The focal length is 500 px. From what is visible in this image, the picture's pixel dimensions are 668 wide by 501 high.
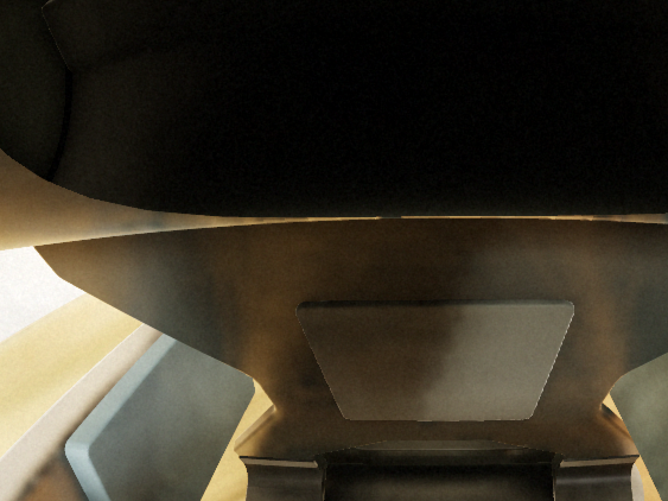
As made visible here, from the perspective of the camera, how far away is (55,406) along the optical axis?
0.152 feet

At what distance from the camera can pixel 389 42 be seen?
0.095ft

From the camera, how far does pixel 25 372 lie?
0.581 feet

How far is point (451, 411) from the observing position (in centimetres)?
6.2

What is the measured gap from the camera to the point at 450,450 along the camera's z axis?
0.092 m

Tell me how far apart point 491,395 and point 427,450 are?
0.042 meters

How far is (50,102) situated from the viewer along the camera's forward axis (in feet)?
0.106

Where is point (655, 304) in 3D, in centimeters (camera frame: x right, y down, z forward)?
(3.1, 0.4, 4.1)

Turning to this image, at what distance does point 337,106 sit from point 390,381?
1.48 inches

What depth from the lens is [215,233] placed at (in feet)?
0.135

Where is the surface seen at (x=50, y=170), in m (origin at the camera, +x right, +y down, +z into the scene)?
(-0.021, -0.006, 0.033)

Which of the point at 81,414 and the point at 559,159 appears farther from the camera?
the point at 81,414

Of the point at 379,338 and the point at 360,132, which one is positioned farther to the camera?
the point at 379,338

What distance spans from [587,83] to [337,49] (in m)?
0.015

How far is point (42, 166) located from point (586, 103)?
1.44 inches

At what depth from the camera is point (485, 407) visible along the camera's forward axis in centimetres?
6.0

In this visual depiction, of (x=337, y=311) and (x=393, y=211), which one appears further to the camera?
(x=337, y=311)

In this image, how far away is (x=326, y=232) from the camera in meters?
0.040

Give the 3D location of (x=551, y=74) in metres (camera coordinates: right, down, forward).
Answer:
(0.013, -0.011, 0.027)
